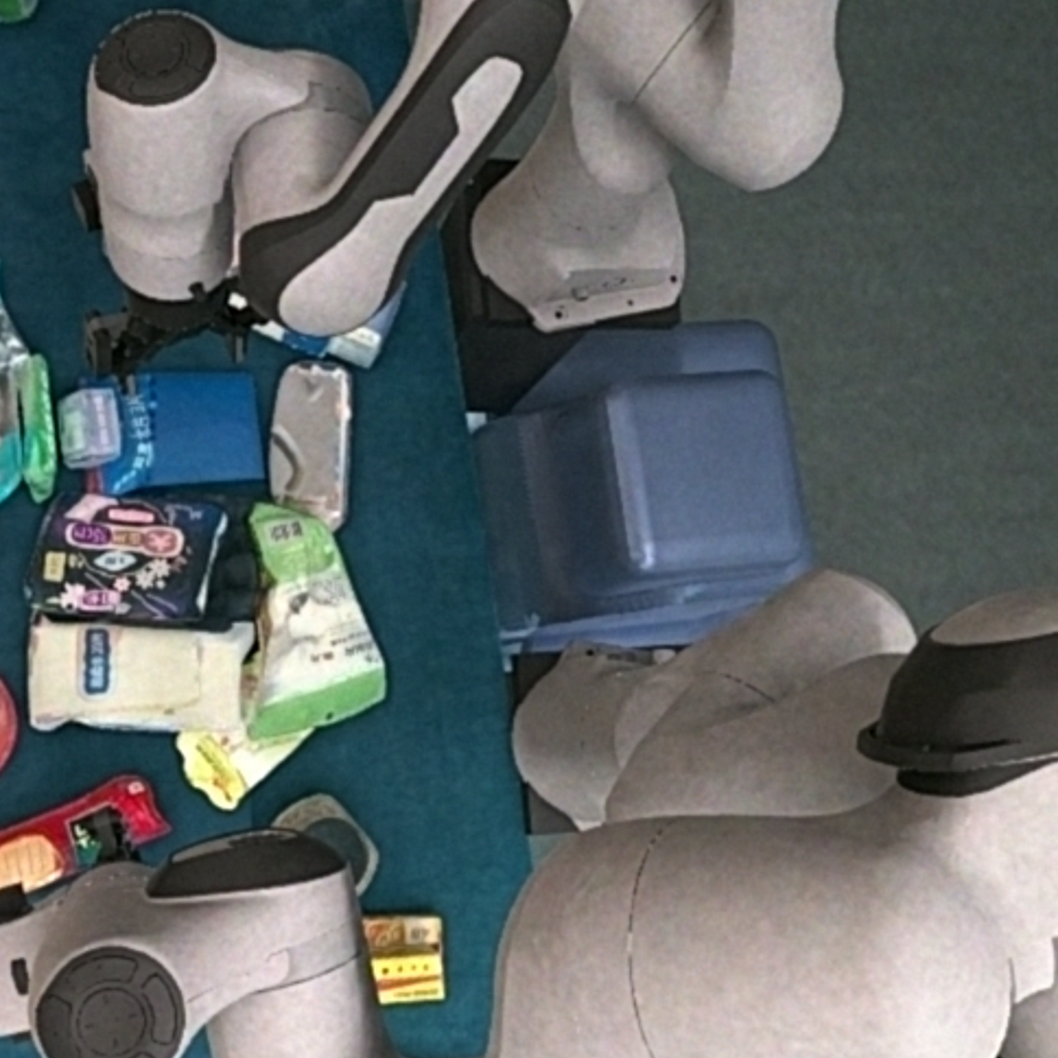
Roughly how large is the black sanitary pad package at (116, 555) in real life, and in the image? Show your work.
Actual size ≈ 15.3 cm
Edge pixels: (35, 548), (212, 564)
Apparent size = √((212 − 35)² + (564 − 548)²) = 178 px
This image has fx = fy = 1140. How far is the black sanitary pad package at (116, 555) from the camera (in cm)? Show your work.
Depth = focal length × actual size / apparent size = 1140 × 15.3 / 178 = 98.0 cm
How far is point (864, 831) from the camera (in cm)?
41.3
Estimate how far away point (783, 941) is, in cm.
39.0
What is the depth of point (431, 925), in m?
1.028
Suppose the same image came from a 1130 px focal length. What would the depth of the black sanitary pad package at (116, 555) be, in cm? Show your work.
Depth = focal length × actual size / apparent size = 1130 × 15.3 / 178 = 97.1 cm
